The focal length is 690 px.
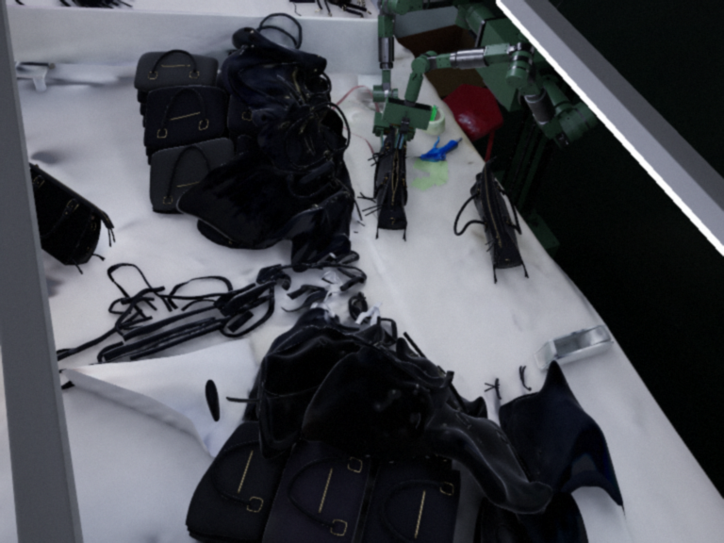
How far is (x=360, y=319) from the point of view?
2.062 m

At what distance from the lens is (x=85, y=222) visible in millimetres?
2106

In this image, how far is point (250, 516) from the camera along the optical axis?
158.8cm

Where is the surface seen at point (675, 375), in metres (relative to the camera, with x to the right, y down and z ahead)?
(1.362, 0.453, 3.004)

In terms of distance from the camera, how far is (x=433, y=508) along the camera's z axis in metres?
1.541

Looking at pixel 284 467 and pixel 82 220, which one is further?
pixel 82 220

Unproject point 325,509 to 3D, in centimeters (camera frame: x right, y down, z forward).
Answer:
(-8.0, 52.3, 151.9)

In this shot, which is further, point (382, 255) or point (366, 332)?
point (382, 255)

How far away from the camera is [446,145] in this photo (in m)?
2.672

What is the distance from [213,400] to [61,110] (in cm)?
152.0

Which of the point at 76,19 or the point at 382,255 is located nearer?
the point at 382,255

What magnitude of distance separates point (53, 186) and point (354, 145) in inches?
42.83

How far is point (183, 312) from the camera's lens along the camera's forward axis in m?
2.120

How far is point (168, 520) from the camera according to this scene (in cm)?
172.6

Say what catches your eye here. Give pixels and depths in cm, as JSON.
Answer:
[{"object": "grey tape dispenser", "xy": [562, 352], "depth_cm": 211.2}, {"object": "black handbag", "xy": [389, 187], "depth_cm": 226.8}]

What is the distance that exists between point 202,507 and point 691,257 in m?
2.790

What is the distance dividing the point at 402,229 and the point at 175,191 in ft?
2.585

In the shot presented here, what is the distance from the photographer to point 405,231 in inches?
94.66
